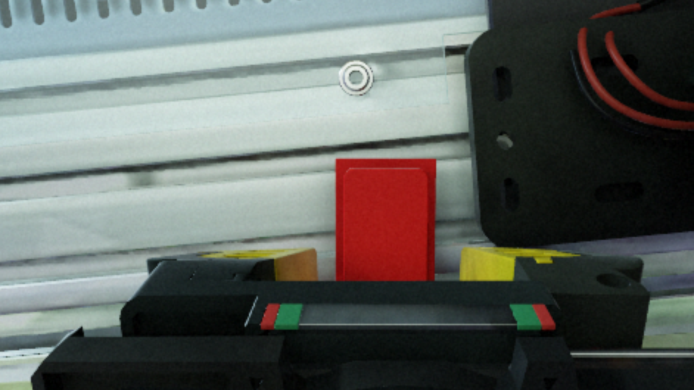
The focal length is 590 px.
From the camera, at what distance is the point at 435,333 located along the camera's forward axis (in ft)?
0.280

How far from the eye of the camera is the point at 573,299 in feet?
0.338

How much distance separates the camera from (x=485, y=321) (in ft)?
0.279

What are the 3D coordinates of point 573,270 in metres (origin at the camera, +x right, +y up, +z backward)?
(0.044, -0.015, -0.111)

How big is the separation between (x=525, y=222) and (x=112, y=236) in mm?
143

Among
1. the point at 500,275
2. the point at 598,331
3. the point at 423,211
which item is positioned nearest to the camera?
the point at 598,331

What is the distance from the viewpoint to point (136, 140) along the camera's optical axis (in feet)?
0.687

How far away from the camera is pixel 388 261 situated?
184 mm

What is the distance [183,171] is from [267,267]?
0.115m

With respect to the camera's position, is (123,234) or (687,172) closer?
(687,172)

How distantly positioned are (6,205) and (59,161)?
0.082ft

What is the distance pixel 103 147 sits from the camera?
0.210 metres

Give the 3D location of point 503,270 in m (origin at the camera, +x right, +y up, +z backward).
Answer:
(0.034, -0.016, -0.127)

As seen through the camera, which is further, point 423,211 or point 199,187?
point 199,187

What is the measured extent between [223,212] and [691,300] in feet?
0.594

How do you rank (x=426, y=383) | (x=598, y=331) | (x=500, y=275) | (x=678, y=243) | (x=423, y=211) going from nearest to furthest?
(x=426, y=383), (x=598, y=331), (x=500, y=275), (x=423, y=211), (x=678, y=243)

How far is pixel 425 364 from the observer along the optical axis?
8.5 cm

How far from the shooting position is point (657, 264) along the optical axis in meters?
0.221

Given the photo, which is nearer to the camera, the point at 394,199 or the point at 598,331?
the point at 598,331

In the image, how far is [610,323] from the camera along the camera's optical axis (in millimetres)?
104

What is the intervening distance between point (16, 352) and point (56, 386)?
0.189 metres

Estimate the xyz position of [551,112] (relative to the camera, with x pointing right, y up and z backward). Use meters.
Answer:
(0.065, 0.026, -0.183)

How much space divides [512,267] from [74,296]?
0.541ft
